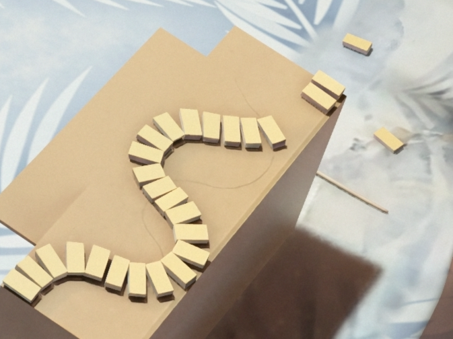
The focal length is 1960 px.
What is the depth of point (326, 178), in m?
1.326
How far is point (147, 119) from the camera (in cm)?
114.4
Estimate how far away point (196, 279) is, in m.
1.084
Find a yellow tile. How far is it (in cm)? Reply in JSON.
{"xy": [168, 202], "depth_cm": 110.4}
